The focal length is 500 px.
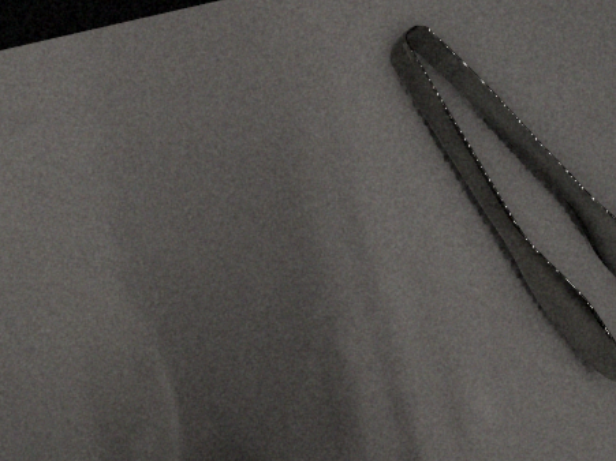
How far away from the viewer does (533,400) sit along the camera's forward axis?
319mm

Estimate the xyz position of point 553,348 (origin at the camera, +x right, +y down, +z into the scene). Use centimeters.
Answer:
(13.8, 7.1, 32.5)

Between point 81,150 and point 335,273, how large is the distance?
0.566 feet

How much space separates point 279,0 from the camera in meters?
0.324

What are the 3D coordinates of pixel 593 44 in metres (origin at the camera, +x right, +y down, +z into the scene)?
(0.171, -0.116, 0.357)

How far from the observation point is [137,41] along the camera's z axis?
0.994 feet

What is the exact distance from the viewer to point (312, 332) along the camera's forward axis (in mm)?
300

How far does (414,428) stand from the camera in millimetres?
303

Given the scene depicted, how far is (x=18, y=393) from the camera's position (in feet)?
0.860

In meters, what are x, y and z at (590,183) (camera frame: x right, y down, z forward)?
(0.165, -0.028, 0.344)

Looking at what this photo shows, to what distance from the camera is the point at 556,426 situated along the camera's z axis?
0.319 meters

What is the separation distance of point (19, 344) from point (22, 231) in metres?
0.068

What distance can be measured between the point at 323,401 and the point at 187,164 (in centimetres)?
16.3

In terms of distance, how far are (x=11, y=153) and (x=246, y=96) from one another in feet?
0.492

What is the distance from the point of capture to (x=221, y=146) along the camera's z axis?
0.304m

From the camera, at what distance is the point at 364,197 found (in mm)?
317
